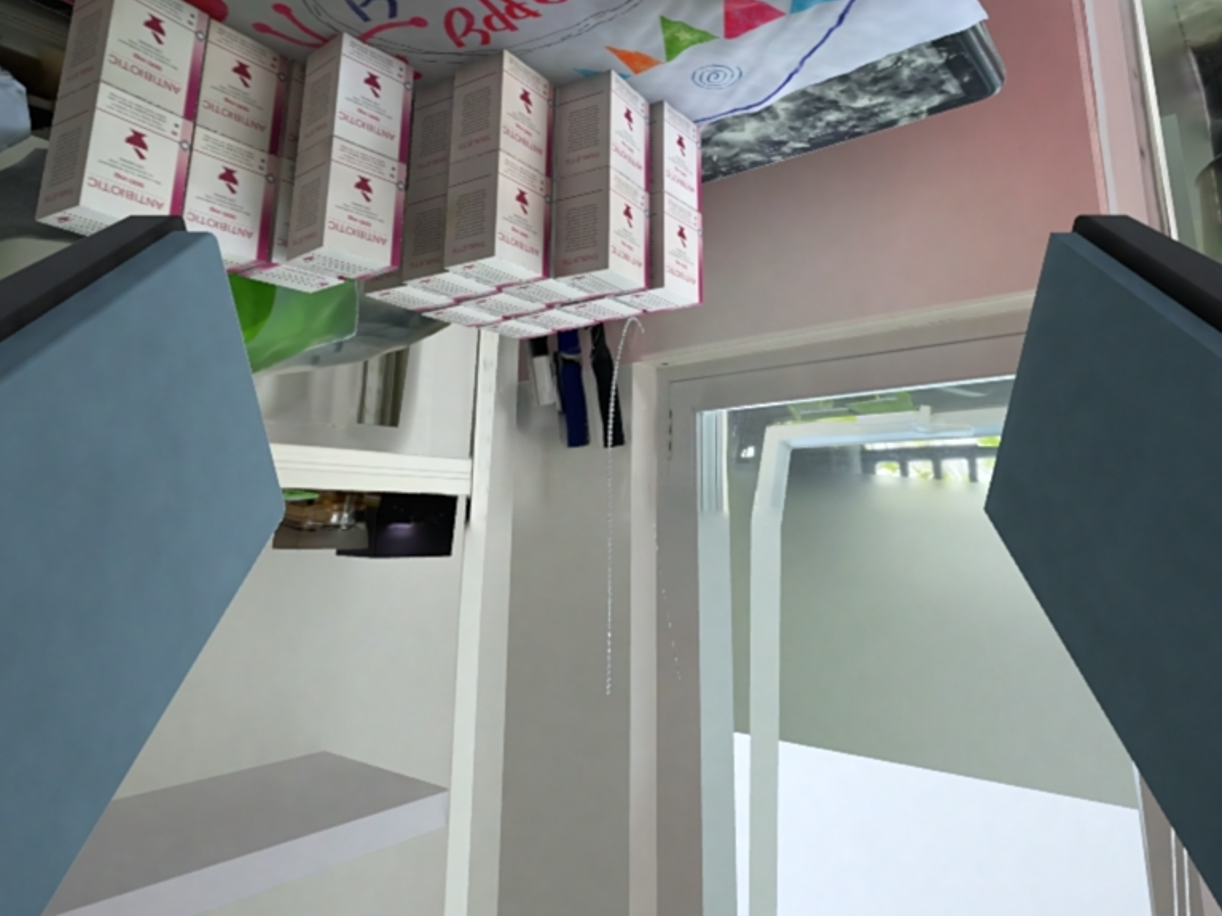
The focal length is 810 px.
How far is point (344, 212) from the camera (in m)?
0.64
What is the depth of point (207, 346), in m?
0.06
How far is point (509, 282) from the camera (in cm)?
71.5
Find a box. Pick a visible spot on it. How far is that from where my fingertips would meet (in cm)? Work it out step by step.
Where the fingertips would meet: pixel (631, 382), depth ≈ 7.1 cm
Box: pixel (359, 105), depth ≈ 66.8 cm
Ahead = object depth − fingertip depth = 66.8 − 7.1 = 59.7 cm
Right of the fingertips ≈ -23.6 cm
Down from the fingertips ≈ -20.0 cm
Total distance = √(ahead² + right² + down²) = √(59.7² + (-23.6)² + (-20.0)²) = 67.2 cm
